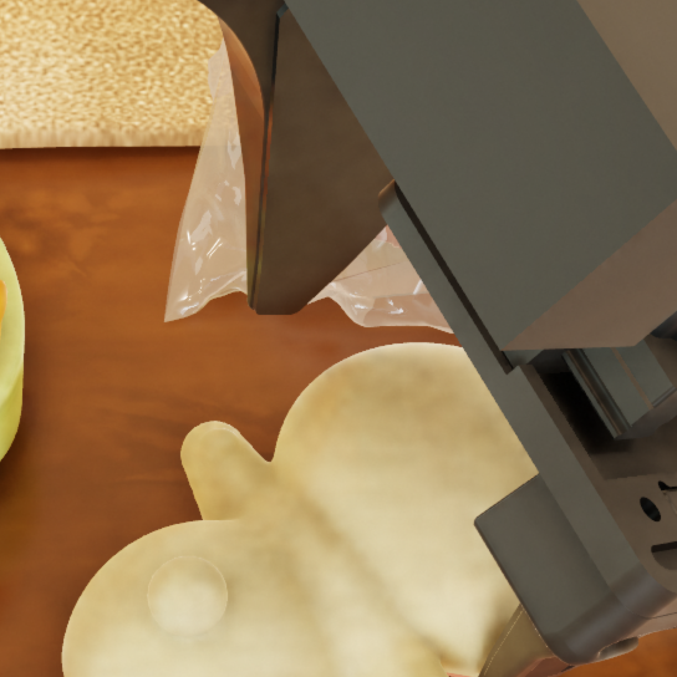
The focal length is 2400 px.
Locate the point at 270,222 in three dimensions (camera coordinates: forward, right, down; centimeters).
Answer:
(38.1, -1.1, -1.8)

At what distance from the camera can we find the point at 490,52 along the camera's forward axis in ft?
0.719

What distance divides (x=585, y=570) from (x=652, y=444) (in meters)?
0.026

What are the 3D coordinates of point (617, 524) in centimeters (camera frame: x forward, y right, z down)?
(26.5, 3.1, 2.1)

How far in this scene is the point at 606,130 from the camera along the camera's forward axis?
8.35 inches

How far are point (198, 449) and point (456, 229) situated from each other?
180 millimetres

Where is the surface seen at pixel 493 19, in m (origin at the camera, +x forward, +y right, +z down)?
(0.219, 0.014, -0.029)

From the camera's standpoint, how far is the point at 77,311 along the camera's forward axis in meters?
0.456

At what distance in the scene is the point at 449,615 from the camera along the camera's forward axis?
375 mm

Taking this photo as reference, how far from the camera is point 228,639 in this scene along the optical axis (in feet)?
1.185

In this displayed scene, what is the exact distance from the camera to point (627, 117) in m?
0.211

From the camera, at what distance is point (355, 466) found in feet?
1.244

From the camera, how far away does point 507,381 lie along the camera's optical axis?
0.898 ft

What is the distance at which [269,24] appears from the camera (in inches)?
13.10

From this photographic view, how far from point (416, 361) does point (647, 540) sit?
0.129 metres
